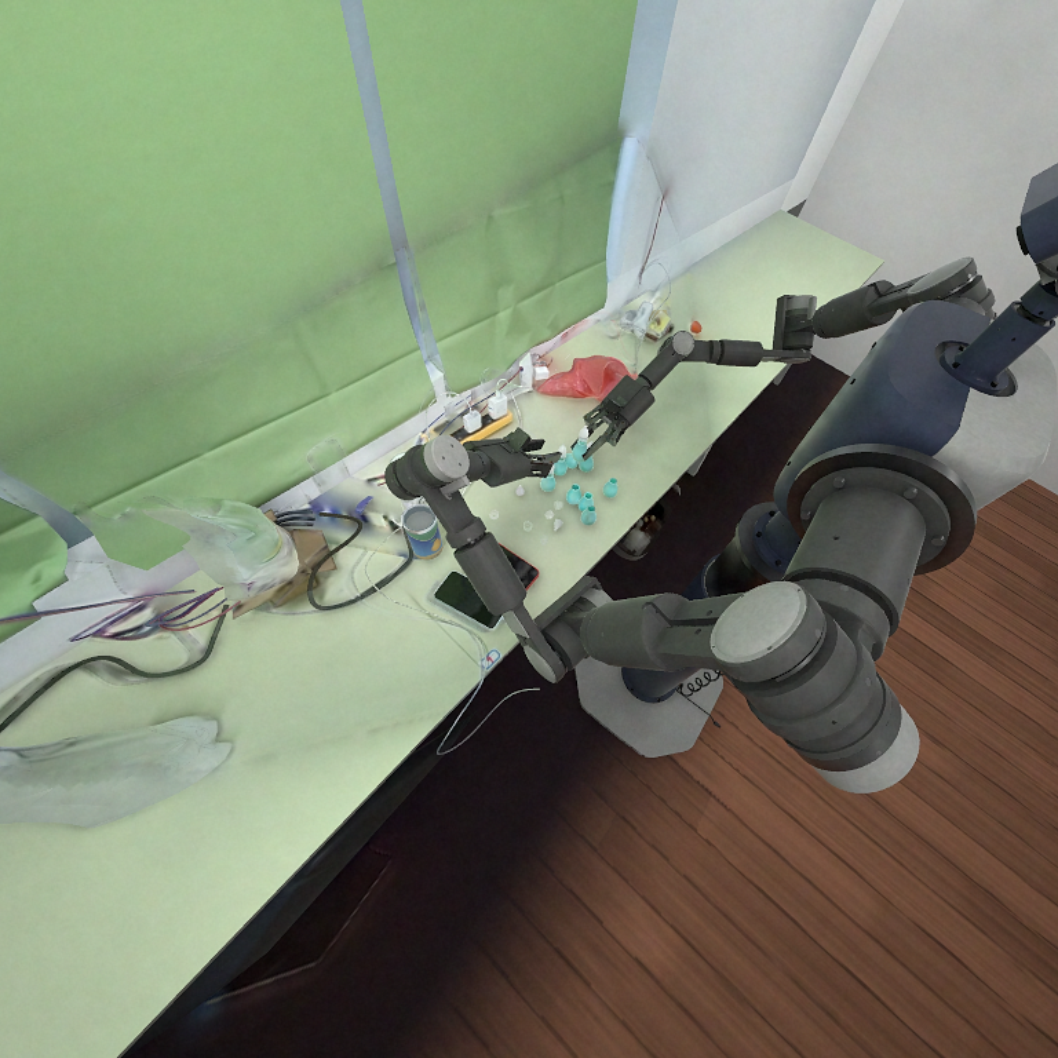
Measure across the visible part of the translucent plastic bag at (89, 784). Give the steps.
Real size ≈ 13.2 cm
Opposite edges: (82, 735), (96, 826)
Size in pixels = sqrt((96 - 82)^2 + (826 - 735)^2) = 92 px
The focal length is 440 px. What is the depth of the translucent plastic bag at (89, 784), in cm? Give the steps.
Distance = focal length * real size / size in pixels = 440 * 13.2 / 92 = 63.1 cm
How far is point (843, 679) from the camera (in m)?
0.331
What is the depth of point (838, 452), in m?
0.463
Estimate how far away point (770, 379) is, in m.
1.461
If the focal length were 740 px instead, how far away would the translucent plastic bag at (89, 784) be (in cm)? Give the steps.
Distance = focal length * real size / size in pixels = 740 * 13.2 / 92 = 106.2 cm
